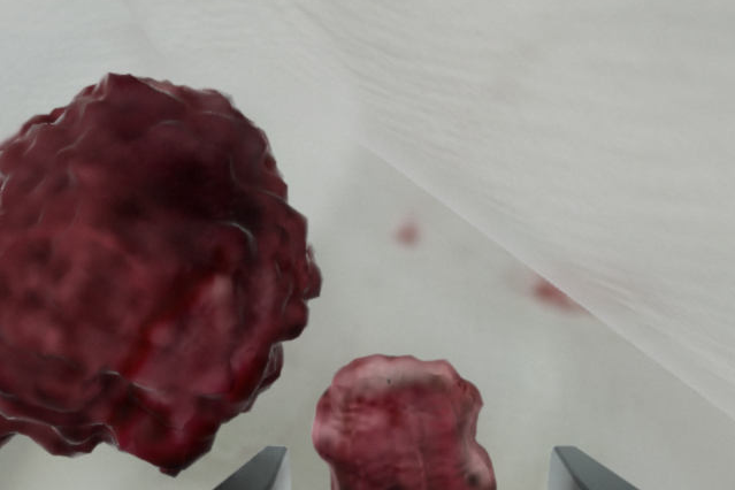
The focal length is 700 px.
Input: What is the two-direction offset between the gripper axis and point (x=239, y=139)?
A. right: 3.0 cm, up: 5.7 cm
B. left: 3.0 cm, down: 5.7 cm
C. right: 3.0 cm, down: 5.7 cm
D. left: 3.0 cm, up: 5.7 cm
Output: D.
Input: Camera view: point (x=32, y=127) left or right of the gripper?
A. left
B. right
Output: A.
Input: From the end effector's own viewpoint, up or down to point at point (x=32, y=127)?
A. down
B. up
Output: B.
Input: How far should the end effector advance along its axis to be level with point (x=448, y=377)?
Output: 0.7 cm
